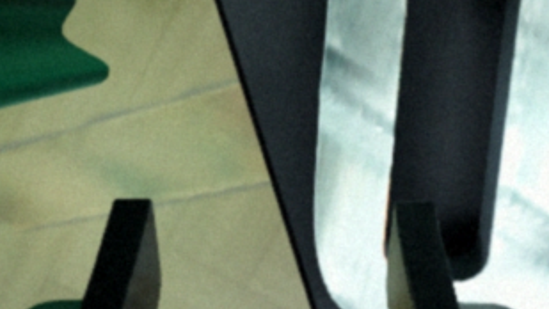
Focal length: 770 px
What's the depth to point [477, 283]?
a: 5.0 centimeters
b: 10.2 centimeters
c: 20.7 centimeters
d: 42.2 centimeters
c: 20.7 centimeters
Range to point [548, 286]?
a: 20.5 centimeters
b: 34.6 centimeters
a: 20.5 centimeters
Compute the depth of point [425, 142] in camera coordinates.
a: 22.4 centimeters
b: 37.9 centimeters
a: 22.4 centimeters
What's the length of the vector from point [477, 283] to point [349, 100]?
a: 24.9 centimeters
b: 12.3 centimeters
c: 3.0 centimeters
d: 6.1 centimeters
d: 6.1 centimeters
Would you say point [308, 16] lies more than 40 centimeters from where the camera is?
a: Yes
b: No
b: No
